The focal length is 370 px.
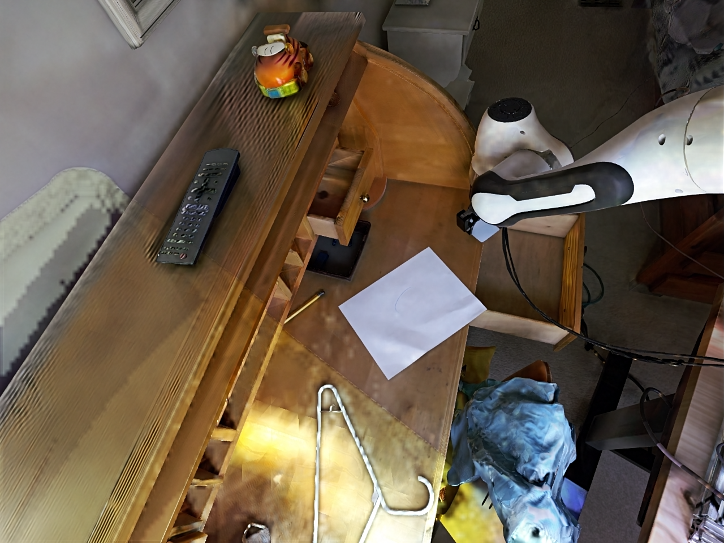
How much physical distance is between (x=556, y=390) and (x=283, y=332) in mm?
603

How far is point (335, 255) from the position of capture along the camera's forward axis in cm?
96.6

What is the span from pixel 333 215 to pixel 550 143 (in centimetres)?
44.3

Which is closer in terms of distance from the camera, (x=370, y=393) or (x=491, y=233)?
(x=370, y=393)

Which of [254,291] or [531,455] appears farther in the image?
[531,455]

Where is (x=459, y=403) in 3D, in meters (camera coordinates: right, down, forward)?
(0.265, 0.361, 0.999)

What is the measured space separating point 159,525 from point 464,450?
24.18 inches

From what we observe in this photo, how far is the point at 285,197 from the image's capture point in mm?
590

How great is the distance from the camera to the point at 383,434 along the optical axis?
75.8cm

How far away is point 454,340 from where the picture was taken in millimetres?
825

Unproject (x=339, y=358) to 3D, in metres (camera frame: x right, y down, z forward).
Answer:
(-0.052, 0.200, 0.843)

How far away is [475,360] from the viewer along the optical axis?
1.046m

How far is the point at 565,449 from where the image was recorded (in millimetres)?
682

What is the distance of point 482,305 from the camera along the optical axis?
84.8 centimetres

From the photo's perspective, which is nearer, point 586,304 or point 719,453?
point 719,453

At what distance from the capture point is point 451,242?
939mm

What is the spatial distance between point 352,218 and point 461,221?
248 millimetres

